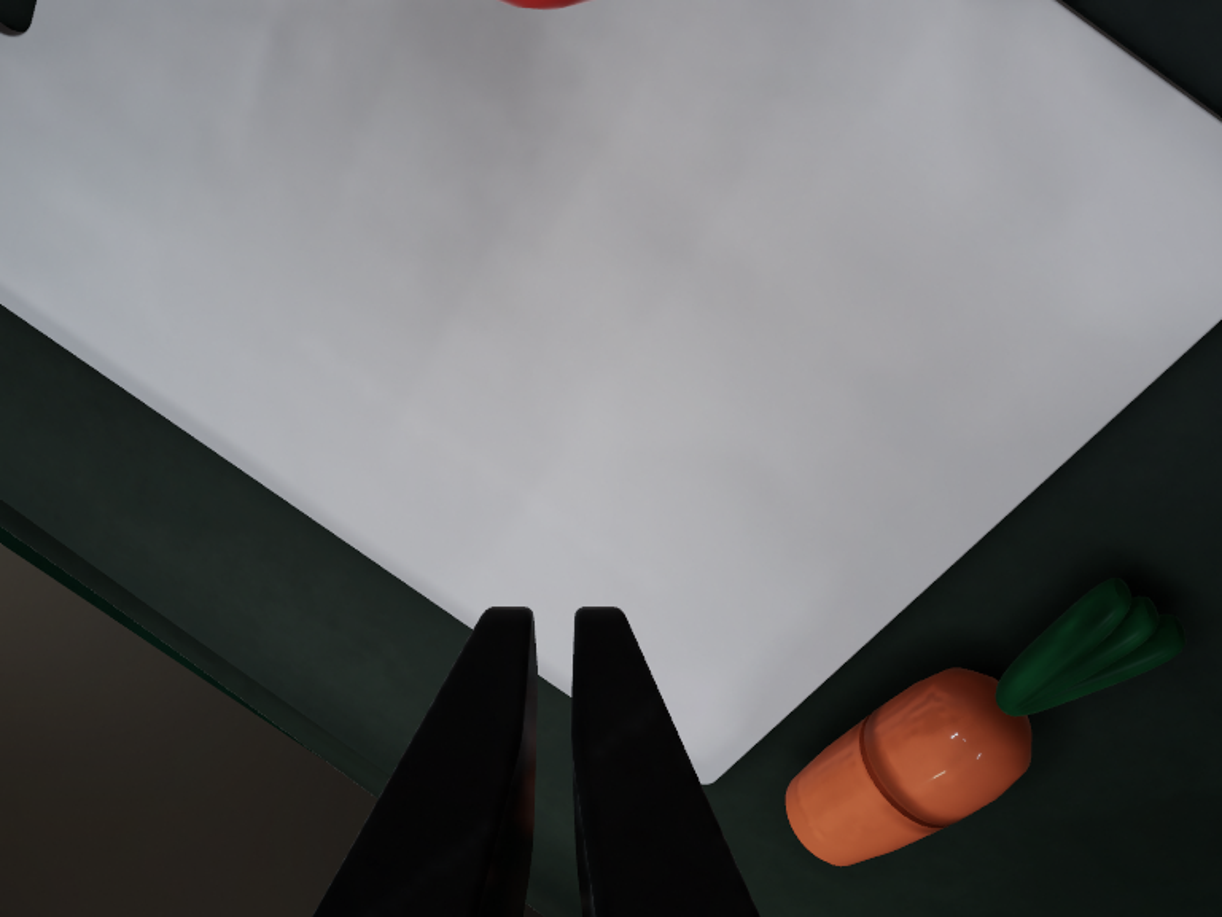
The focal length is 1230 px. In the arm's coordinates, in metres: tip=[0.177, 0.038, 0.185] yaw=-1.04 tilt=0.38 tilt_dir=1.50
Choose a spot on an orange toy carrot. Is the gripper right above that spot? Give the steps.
Orange toy carrot: at (920, 790)
Spot straight below the gripper: (895, 18)
Error right in the picture ≈ 0.038 m
Error up in the picture ≈ -0.217 m
Picture right, in the arm's axes = (cos(yaw), sin(yaw)) = (cos(-1.04), sin(-1.04)) = (0.506, -0.862)
Picture up, in the arm's axes = (-sin(yaw), cos(yaw)) = (0.862, 0.506)
Move = error right * picture right + error up * picture up = 0.038 * (0.506, -0.862) + (-0.217) * (0.862, 0.506) = (-0.168, -0.143) m
Goal = tip + move = (0.177, 0.038) + (-0.168, -0.143) = (0.009, -0.105) m
Length of the move = sqrt((-0.168)^2 + (-0.143)^2) = 0.221 m
Lined up (within 0.02 m)? 0.221 >= 0.02, so no
